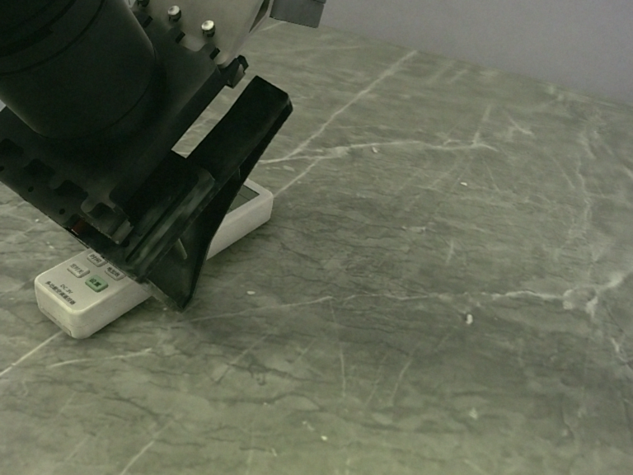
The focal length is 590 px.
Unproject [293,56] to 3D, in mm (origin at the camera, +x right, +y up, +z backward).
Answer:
(-23, 187, -605)

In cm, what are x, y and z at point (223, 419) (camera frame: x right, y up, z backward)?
(-4.2, -8.3, -26.8)

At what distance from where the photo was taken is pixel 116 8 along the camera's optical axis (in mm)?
197

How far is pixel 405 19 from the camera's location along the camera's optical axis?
676 mm

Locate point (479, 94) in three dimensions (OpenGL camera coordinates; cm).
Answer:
(17.0, 15.0, -61.5)

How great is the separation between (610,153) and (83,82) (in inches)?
20.12

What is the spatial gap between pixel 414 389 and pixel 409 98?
0.351 meters

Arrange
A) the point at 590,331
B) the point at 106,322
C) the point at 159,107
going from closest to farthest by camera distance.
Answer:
1. the point at 159,107
2. the point at 106,322
3. the point at 590,331

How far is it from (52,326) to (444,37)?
552 mm

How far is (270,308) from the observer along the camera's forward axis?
0.326m

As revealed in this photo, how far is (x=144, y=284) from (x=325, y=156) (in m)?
0.260

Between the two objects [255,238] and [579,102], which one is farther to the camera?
[579,102]

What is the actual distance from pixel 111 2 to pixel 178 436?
0.177 metres

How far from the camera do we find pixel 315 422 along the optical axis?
0.275m

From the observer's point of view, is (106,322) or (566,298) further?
(566,298)

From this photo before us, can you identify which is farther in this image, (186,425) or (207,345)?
(207,345)

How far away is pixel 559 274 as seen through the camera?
0.398 m

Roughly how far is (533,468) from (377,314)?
0.111 metres

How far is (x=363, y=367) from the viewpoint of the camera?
1.002 feet

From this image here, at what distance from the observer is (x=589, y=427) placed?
0.301 metres

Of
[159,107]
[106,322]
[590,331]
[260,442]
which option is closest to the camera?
[159,107]

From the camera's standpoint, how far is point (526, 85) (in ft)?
2.161

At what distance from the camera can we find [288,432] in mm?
268
